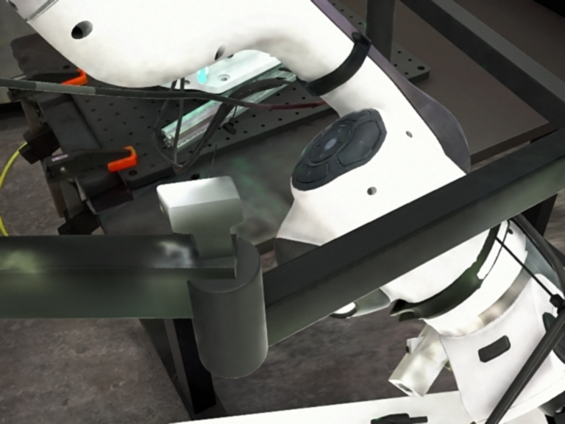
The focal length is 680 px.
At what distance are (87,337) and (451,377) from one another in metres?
0.87

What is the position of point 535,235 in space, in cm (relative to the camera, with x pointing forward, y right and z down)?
(40.5, 15.1, 1.4)

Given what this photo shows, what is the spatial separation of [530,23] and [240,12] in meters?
0.80

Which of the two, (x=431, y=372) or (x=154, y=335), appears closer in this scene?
(x=431, y=372)

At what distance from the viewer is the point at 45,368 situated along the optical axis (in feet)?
5.26

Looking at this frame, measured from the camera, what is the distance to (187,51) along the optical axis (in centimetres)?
38.9

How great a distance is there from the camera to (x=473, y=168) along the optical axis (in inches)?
81.97

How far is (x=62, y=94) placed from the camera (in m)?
0.97

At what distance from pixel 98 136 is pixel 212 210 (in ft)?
2.34

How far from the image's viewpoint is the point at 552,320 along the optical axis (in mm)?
395

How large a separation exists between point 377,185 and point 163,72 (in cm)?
14.0

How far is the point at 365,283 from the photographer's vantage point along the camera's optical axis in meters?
0.27

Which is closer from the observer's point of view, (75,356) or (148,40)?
(148,40)

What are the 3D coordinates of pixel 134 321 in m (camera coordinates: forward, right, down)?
(1.696, -0.369, 0.272)

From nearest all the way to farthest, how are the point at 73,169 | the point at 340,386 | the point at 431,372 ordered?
the point at 431,372 < the point at 73,169 < the point at 340,386

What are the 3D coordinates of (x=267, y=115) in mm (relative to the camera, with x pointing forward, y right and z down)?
(893, -20, -126)

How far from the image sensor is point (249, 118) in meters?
0.89

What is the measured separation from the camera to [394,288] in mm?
426

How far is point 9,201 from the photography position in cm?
203.7

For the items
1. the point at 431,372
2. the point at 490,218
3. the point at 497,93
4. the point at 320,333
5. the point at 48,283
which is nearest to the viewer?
the point at 48,283

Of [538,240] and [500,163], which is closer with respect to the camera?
[500,163]

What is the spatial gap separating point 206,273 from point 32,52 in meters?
0.96

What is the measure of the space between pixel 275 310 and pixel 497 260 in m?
0.21
